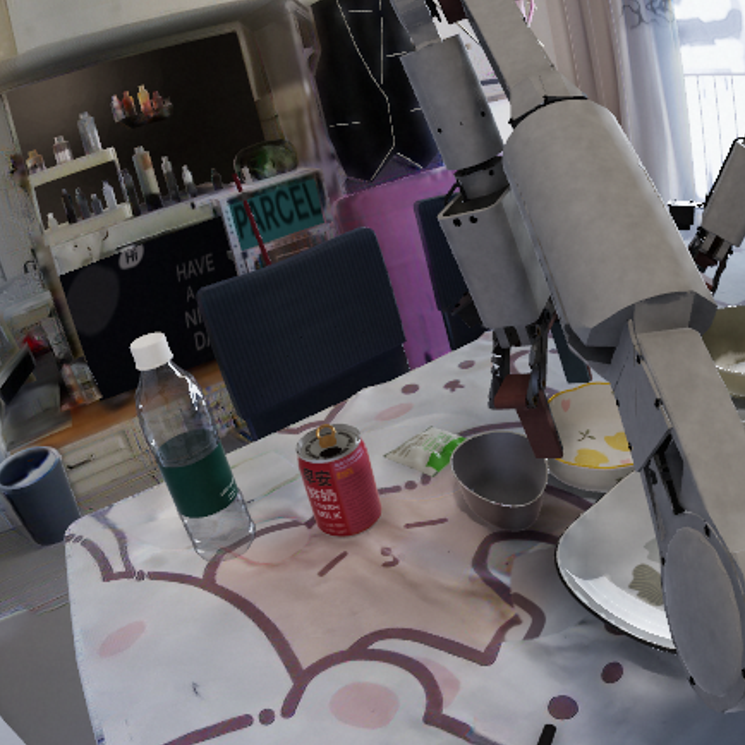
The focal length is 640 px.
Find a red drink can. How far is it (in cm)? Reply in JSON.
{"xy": [344, 495], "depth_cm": 54.9}
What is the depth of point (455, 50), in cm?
35.1
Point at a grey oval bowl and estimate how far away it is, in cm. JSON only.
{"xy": [496, 495], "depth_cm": 57.6}
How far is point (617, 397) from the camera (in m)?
0.207
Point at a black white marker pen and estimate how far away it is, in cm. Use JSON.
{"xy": [545, 738], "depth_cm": 32.6}
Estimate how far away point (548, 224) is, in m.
0.218
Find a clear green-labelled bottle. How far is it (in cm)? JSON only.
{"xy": [170, 405], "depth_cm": 50.5}
